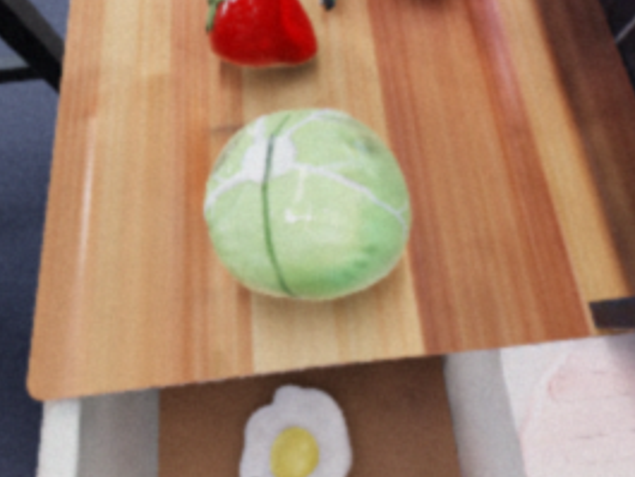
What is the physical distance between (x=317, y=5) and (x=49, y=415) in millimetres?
191

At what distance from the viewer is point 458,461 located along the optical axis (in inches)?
10.88

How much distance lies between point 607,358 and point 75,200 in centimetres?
20.3

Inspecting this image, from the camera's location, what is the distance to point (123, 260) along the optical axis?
0.642 ft

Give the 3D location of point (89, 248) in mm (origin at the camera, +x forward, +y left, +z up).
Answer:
(197, 84, 0)

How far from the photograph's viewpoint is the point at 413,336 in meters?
0.188

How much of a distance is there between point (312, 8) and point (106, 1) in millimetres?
94

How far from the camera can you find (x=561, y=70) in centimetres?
20.7

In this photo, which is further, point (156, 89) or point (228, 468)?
point (228, 468)

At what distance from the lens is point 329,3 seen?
0.208m

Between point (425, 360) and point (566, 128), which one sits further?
point (425, 360)

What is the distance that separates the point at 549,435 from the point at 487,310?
4.2 centimetres

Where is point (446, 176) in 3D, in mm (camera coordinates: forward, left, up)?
(199, -52, 27)

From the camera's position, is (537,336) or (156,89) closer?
(537,336)

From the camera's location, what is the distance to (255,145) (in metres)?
0.139

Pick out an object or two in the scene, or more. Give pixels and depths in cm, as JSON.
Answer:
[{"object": "green cabbage", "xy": [319, 168], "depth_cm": 13.4}]

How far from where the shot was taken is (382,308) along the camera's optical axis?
19.0 centimetres

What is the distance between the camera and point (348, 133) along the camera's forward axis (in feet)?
0.471
